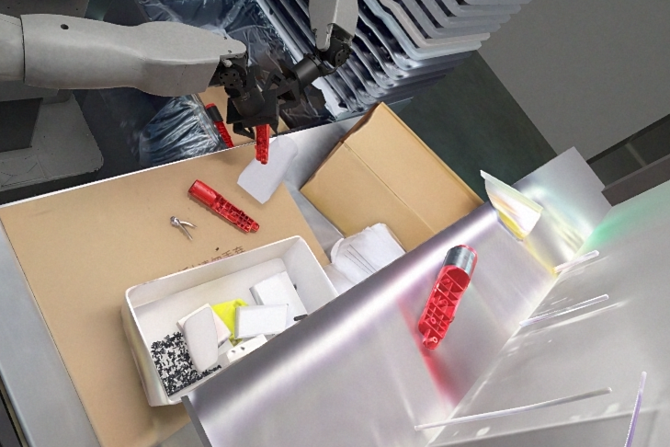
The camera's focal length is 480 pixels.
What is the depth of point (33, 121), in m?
1.370
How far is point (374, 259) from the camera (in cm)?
107.1
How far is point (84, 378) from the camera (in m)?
0.717
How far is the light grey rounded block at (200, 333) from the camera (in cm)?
78.0
